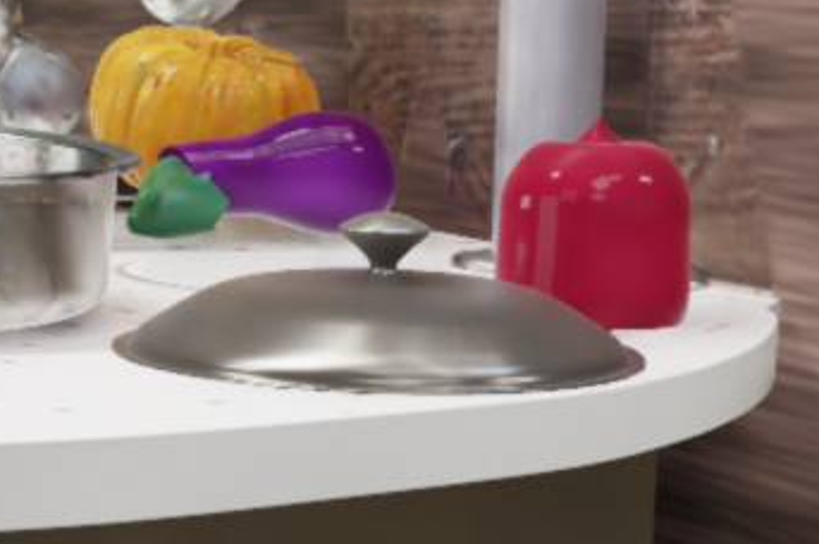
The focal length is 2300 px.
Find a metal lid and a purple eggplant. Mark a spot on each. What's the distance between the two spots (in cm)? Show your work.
Metal lid: at (428, 325), depth ≈ 37.5 cm
Purple eggplant: at (337, 153), depth ≈ 59.4 cm
Gap in the image plane ≈ 6.1 cm
Depth gap = 59.4 - 37.5 = 21.9 cm
Straight-line distance = √(gap in the image plane² + depth gap²) = √(6.1² + 21.9²) = 22.7 cm
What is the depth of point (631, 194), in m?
0.449
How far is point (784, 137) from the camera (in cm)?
51.6
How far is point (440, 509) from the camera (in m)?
0.526
